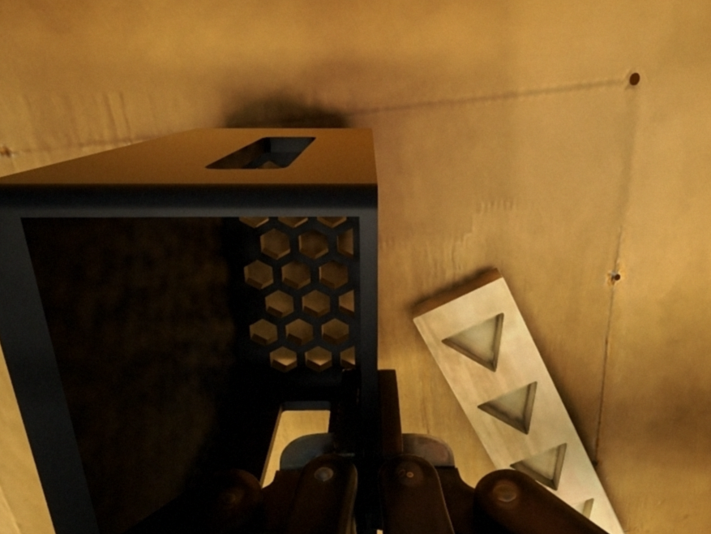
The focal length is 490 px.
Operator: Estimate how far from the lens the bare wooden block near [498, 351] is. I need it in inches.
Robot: It's about 10.4 in away.
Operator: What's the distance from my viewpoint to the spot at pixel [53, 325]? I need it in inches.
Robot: Roughly 4.1 in from the viewpoint.
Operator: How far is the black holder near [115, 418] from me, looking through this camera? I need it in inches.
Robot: Depth: 5.1 in.
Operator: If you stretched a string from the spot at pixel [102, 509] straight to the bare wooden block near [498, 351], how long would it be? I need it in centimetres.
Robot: Roughly 19.9 cm in a straight line.
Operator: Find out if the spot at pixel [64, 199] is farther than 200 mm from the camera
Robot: Nope.
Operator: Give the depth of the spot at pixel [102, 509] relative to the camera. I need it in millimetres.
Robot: 123 mm from the camera.
